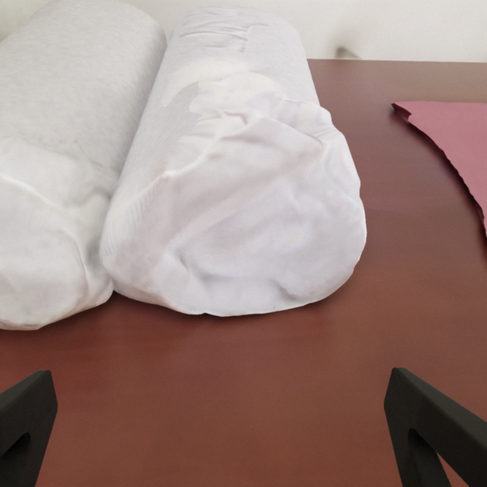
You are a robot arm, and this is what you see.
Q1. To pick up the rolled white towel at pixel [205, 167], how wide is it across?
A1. 5.1 inches

